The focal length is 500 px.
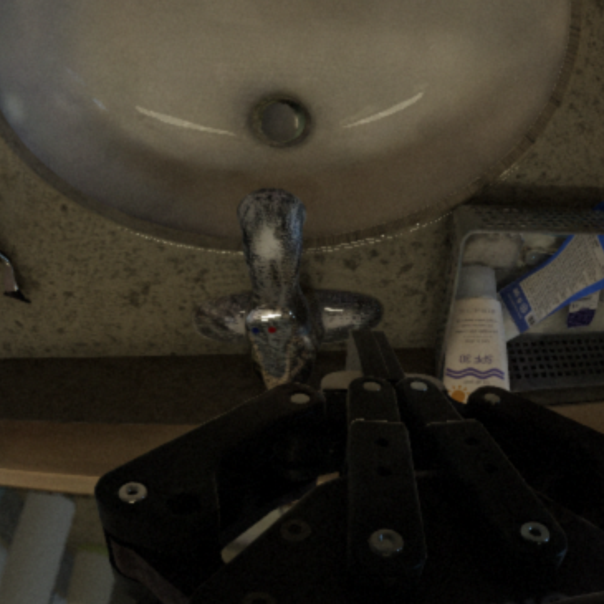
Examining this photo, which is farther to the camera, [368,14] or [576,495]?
[368,14]

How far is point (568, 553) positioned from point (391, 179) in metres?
0.391

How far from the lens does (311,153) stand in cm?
48.1

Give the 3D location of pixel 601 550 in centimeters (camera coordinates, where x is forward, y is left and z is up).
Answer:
(7.2, -5.5, -4.3)

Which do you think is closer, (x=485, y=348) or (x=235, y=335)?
(x=485, y=348)

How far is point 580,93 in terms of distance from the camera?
298 mm

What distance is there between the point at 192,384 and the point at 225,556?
0.516ft

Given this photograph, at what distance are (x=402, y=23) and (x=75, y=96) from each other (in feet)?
0.974

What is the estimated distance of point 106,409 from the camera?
0.399 m

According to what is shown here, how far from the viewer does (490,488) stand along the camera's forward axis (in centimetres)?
8.0

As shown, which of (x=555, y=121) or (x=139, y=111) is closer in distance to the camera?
(x=555, y=121)

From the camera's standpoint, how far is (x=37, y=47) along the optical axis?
33.9 centimetres

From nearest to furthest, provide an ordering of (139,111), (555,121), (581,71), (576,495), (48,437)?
(576,495)
(581,71)
(555,121)
(48,437)
(139,111)

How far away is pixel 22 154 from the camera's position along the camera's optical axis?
1.078ft

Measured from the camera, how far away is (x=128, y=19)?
376mm

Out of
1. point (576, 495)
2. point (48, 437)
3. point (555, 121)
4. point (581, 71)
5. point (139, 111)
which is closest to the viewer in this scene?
point (576, 495)

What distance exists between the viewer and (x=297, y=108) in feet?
1.512

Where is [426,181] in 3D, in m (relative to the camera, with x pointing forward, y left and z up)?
(0.403, -0.104, 0.101)

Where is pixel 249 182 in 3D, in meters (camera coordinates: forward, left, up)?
(0.471, 0.050, 0.115)

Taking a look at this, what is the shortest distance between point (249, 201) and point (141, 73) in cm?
22.7

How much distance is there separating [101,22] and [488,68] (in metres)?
0.336

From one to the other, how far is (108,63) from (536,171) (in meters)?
0.371

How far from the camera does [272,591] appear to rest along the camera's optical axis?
0.215 feet
